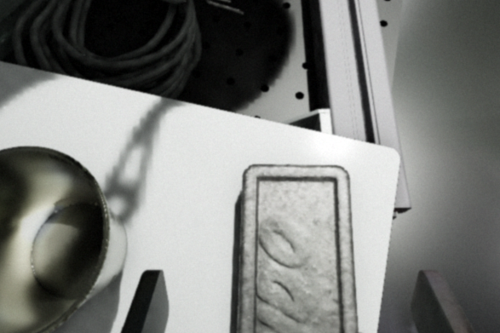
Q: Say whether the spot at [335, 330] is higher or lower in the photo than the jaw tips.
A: lower
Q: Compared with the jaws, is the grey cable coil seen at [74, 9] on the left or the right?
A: left
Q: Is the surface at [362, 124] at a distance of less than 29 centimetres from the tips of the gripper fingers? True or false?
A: true
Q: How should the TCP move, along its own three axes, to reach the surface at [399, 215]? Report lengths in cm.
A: right: 8.0 centimetres; down: 5.3 centimetres; forward: 9.7 centimetres
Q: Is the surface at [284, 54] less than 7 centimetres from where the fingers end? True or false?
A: false
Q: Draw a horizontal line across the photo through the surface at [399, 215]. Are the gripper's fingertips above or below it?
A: below
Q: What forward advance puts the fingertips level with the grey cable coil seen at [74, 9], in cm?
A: 19.1 centimetres
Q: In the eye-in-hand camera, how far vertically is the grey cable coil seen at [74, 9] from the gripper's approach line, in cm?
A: up: 6.3 centimetres
